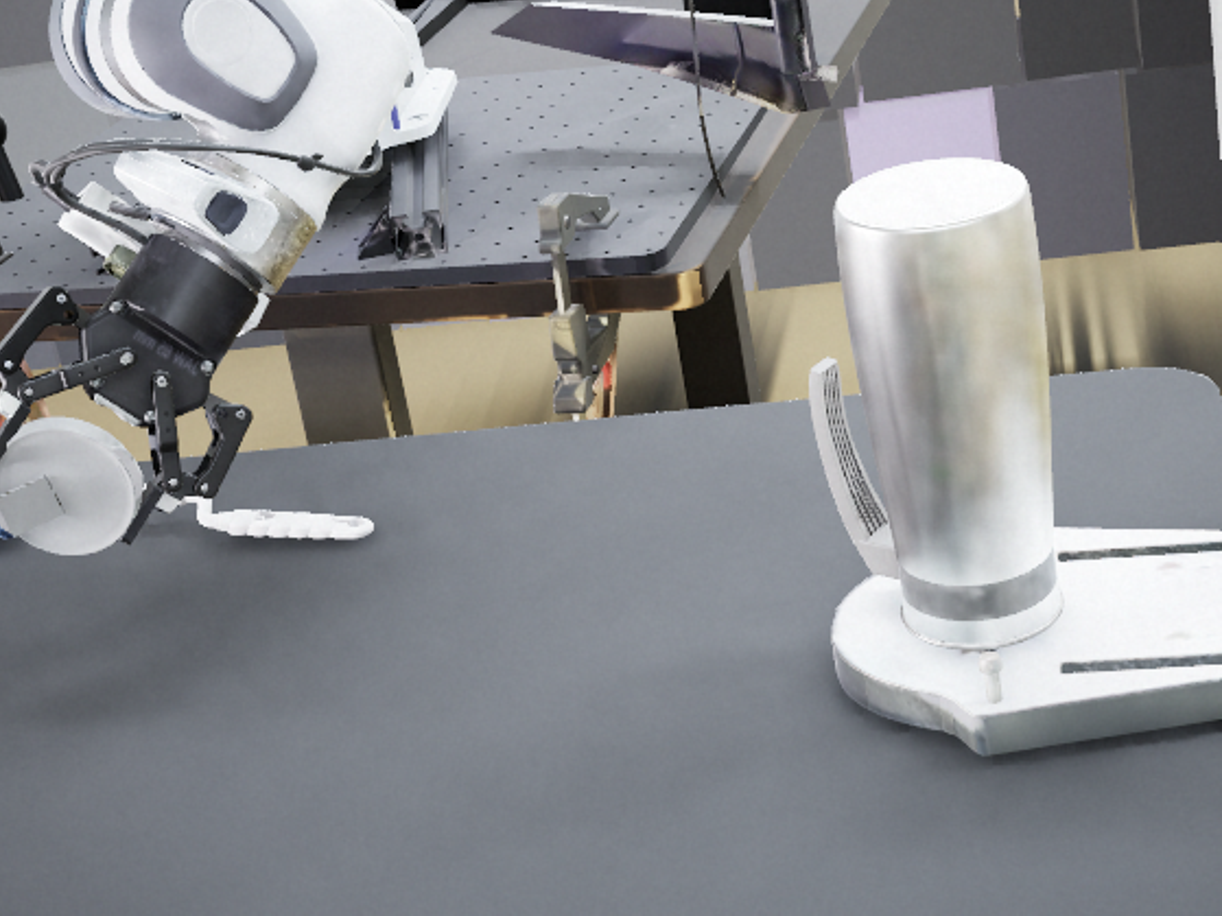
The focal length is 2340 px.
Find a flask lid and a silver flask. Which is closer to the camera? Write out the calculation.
Flask lid: pixel (47, 475), depth ≈ 133.2 cm
Silver flask: pixel (987, 536), depth ≈ 113.7 cm
Depths: 113.7 < 133.2
Closer: silver flask
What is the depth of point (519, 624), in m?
1.33
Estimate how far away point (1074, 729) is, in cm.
111.6
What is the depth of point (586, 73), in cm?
202.6
